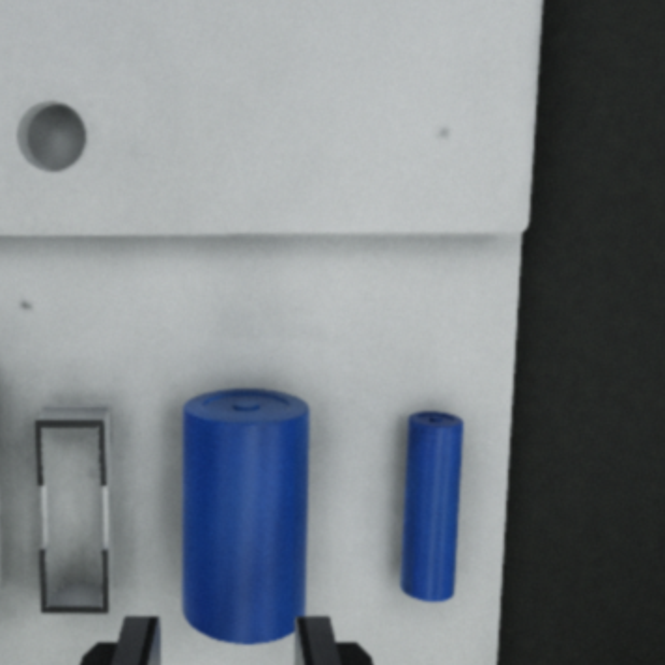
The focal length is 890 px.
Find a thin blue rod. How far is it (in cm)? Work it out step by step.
Pixel: (443, 439)
Edges: (426, 601), (436, 411)
Apparent size = √((436 − 426)² + (601 − 411)²) = 190 px
True size ≈ 5.2 cm
Depth = focal length × true size ÷ apparent size = 890 × 5.2 ÷ 190 = 24.4 cm
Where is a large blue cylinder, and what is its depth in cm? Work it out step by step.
Pixel: (256, 477)
Edges: (242, 644), (247, 388)
Apparent size = √((247 − 242)² + (644 − 388)²) = 256 px
True size ≈ 6.5 cm
Depth = focal length × true size ÷ apparent size = 890 × 6.5 ÷ 256 = 22.6 cm
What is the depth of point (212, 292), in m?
0.243
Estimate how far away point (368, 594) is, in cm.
25.7
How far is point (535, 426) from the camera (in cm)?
25.6
